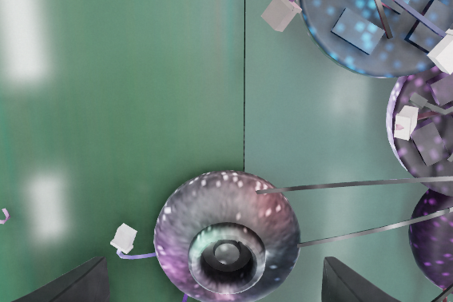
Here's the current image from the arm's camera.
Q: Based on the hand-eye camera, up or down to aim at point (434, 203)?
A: Up.
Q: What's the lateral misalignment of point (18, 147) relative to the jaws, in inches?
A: Left 2.2 inches.
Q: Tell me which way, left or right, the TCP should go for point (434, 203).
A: Right.
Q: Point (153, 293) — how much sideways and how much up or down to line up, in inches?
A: Left 0.8 inches; down 0.8 inches.
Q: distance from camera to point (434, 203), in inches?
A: 5.4 inches.
